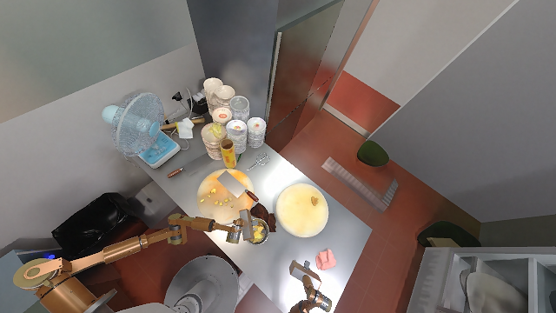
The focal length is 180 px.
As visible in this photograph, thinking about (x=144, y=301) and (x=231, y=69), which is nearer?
(x=231, y=69)

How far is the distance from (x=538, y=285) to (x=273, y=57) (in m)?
2.24

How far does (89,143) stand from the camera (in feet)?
3.63

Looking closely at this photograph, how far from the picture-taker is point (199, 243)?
180.4 cm

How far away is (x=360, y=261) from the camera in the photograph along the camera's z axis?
1.95 meters

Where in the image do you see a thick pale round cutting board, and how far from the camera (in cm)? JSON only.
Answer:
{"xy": [288, 211], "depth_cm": 121.3}

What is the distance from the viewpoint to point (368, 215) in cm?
221.2

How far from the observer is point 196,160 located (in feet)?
4.41

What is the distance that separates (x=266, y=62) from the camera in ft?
3.08

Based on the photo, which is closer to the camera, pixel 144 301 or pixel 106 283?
pixel 106 283

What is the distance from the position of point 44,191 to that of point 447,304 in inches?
121.65

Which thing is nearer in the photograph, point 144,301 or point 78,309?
point 78,309

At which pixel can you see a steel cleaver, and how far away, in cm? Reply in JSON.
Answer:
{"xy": [232, 183], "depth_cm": 122.6}

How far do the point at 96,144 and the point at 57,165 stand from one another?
209 mm

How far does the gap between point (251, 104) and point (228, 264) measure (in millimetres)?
1315

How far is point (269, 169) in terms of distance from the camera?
4.626ft

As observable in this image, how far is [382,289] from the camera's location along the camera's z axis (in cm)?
186.0

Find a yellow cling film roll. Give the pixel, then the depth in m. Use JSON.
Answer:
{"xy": [227, 154], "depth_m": 1.131}

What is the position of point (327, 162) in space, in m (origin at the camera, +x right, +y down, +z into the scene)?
(0.690, 0.079, 2.477)

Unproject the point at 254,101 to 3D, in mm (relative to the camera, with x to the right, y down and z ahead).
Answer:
(-170, -392, 1253)
